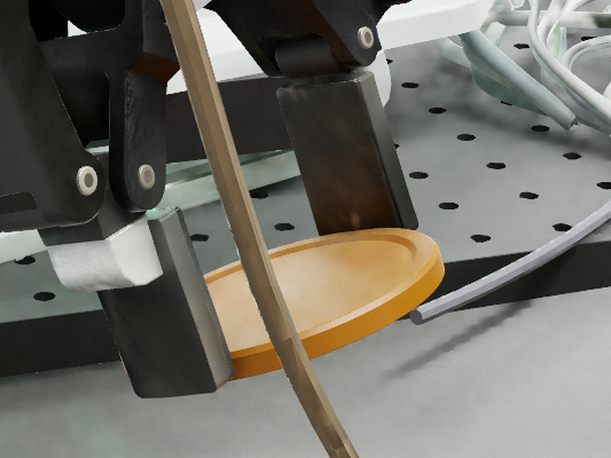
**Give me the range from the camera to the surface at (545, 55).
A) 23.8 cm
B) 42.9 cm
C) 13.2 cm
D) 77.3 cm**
D

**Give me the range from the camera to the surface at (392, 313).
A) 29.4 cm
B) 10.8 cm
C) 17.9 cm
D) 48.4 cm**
D

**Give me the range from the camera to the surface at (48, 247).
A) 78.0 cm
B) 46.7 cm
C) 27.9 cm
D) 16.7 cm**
B

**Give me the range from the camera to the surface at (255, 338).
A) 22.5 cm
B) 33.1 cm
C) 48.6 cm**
C

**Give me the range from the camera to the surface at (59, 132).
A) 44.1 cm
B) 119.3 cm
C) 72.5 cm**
A

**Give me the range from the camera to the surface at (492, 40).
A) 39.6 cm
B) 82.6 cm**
B

